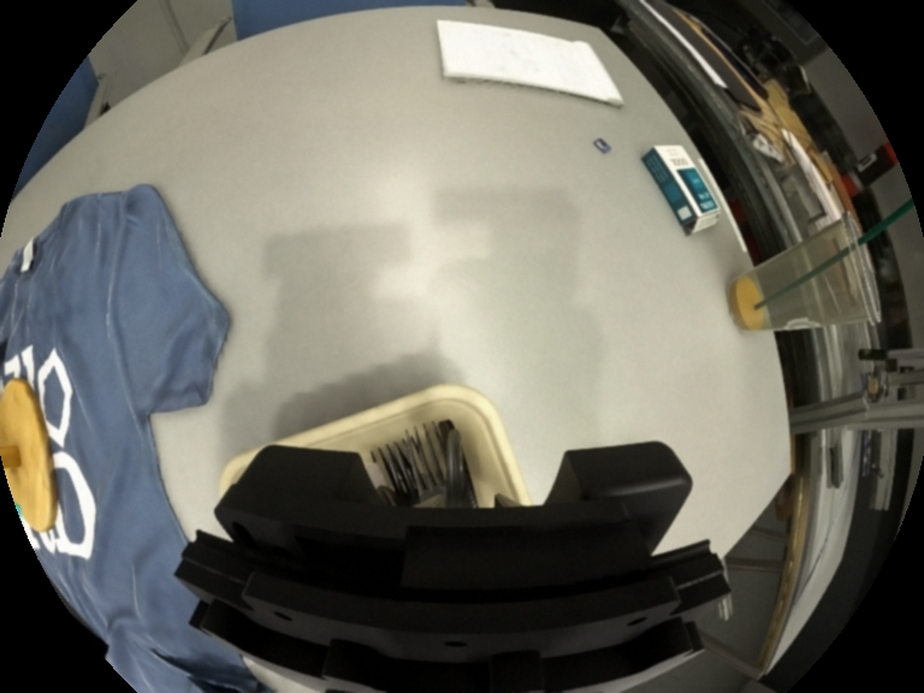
1. How far must the end effector travel sideways and vertically to aim directly at the plastic cup located at x=811, y=274? (Unit: centimetres) A rough figure will do. Write numbers in words.
Twenty-nine centimetres to the right / twelve centimetres up.
2. Q: Based on the wrist camera image, which vertical direction must the end effector shift to point directly at the black plastic utensil located at x=457, y=458?
Up.
3. How much lateral travel brings the tool tip in line with the dark fork located at x=434, y=492? (Unit: centimetres) A rough figure will do. Write numbers in words.
Two centimetres to the left.
4. How far ahead of the fingertips is the small teal box located at x=689, y=208, measured along the gripper's pointing direction? (Unit: centimetres) A rough figure will do. Write numbers in words.
Eighteen centimetres.
5. what's the in-plane offset to the white paper napkin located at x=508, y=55 from the tool tip's line
(Unit: centimetres) A rough figure will do. Write numbers in words.
Four centimetres to the right / thirty-two centimetres up.
6. Work out how far the white paper napkin is from the camera's viewpoint. (Unit: centimetres) A rough figure will do. Write numbers in words.
Twenty-five centimetres.
7. how much to move the arm left or right and up or down so it lines up with the small teal box located at x=689, y=208
(Unit: centimetres) A rough figure will do. Write numbers in words.
Twenty-two centimetres to the right / fifteen centimetres up.
8. Relative to my gripper, is the point at x=193, y=327 on the left or the right?
Left.
